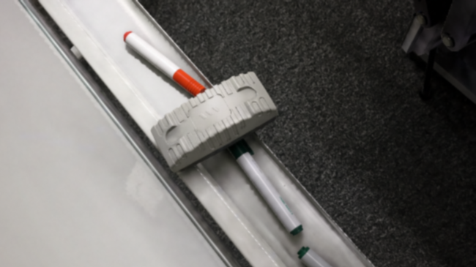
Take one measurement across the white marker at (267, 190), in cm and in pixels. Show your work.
Physical size: about 11.0 cm
Edge pixels: (241, 155), (298, 233)
Size in the image = sqrt((298 - 241)^2 + (233 - 155)^2) = 97 px
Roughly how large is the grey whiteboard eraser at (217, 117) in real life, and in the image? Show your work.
Physical size: about 13.5 cm
Edge pixels: (160, 150), (265, 90)
Size in the image = sqrt((265 - 160)^2 + (150 - 90)^2) = 121 px
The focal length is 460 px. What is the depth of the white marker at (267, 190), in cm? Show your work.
Distance = focal length * physical size / size in the image = 460 * 11.0 / 97 = 52.2 cm
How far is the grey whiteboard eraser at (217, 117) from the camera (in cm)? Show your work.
Distance = focal length * physical size / size in the image = 460 * 13.5 / 121 = 51.3 cm
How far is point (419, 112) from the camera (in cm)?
110.4
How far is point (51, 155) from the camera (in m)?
0.228
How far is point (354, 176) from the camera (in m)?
1.140
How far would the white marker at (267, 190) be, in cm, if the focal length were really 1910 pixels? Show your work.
Distance = focal length * physical size / size in the image = 1910 * 11.0 / 97 = 216.6 cm
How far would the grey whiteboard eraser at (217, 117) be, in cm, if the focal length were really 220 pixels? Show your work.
Distance = focal length * physical size / size in the image = 220 * 13.5 / 121 = 24.5 cm
